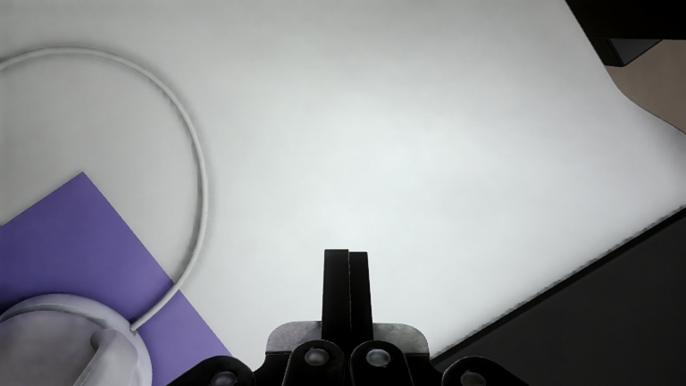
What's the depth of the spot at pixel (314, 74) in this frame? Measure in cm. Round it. Around 42 cm.
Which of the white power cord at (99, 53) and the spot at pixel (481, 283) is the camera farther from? The spot at pixel (481, 283) is the more distant one.
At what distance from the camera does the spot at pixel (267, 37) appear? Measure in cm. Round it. It's roughly 41 cm from the lens.
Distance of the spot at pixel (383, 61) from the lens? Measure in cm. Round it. 42 cm from the camera.
